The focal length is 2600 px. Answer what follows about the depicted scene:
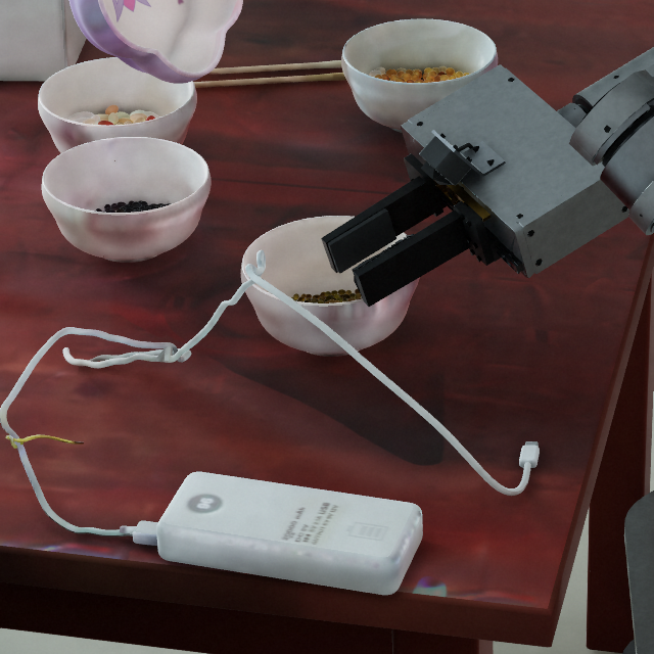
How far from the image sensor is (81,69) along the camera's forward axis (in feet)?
6.67

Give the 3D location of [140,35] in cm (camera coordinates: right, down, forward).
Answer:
(-12.8, -20.0, 178.4)

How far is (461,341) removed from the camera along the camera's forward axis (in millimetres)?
1768

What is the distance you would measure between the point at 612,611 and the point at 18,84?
0.88 m

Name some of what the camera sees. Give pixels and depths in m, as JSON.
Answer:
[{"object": "white rectangular block", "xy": [367, 542], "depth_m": 1.526}, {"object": "light wooden chopstick", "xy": [304, 79], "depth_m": 2.126}, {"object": "white charging cable", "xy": [141, 533], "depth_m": 1.569}, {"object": "white bowl", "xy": [167, 194], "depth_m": 1.925}]

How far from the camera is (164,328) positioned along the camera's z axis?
5.895ft

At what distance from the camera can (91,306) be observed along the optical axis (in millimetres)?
1827

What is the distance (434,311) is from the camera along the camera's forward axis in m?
1.80

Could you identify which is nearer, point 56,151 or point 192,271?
point 192,271

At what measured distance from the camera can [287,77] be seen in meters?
2.13

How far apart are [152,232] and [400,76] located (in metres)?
0.33

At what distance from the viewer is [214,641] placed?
5.419 feet

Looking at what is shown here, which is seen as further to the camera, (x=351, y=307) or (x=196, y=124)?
(x=196, y=124)

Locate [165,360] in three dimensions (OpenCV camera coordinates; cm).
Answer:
(-10.3, 2.1, 165.0)

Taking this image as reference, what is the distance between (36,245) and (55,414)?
0.766ft

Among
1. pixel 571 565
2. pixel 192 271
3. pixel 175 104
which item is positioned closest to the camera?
pixel 571 565

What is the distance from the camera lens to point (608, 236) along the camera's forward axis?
1888mm

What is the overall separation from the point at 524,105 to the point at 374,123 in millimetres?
352
